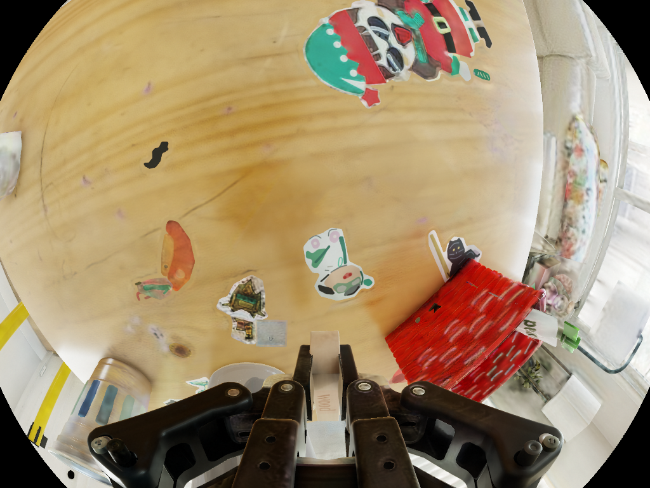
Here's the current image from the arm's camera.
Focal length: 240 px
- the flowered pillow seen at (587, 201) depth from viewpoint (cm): 61.6
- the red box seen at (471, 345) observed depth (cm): 14.9
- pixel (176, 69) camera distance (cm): 9.8
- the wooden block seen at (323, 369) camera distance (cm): 9.9
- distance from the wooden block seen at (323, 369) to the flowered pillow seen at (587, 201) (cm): 129.0
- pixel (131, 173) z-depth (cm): 11.5
